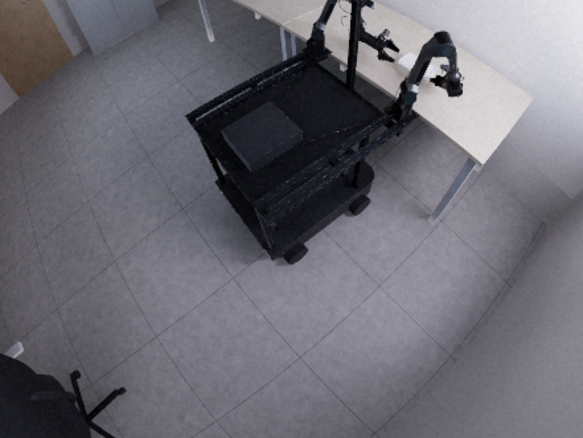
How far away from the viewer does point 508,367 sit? 1.00 m
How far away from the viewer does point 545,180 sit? 1.65 m
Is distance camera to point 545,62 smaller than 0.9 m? nope
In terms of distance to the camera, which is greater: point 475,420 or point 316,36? point 316,36
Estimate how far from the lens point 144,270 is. 1.93 m
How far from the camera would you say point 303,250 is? 1.81 m
